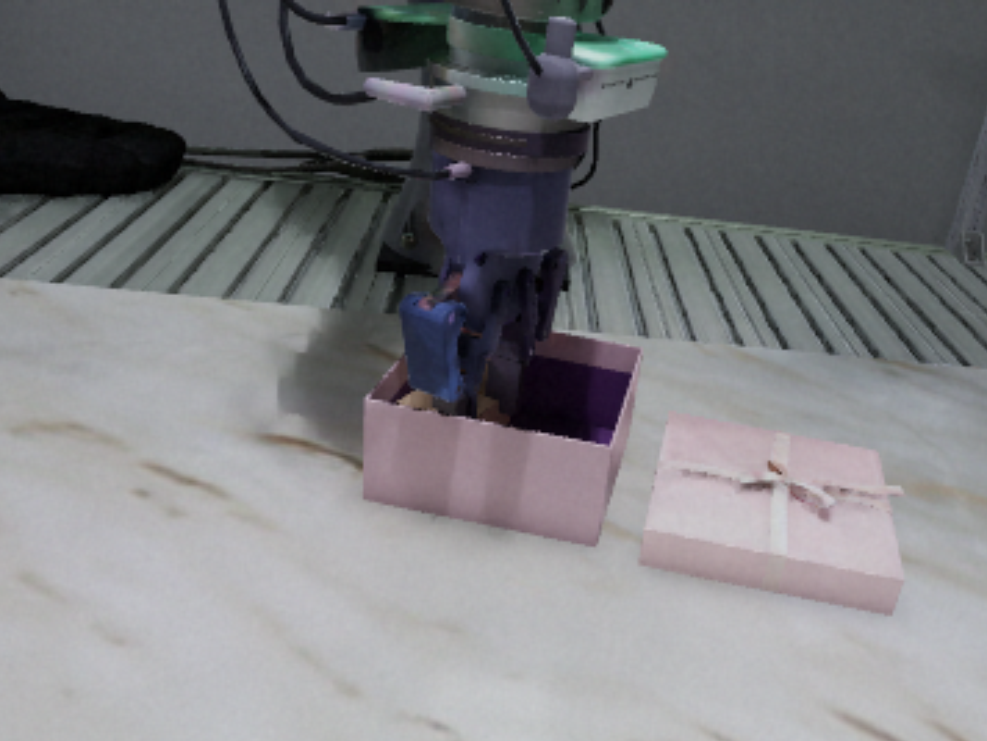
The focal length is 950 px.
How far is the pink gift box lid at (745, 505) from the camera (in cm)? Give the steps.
Physical span ≈ 15.0 cm
Edges: (651, 486), (894, 535)
Apparent span = √((894 - 651)² + (535 - 486)²) = 248 px
Depth = focal length · physical span / apparent span = 950 · 15.0 / 248 = 57.5 cm
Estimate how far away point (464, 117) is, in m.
0.462
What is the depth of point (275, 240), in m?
0.938
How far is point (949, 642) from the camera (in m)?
0.533
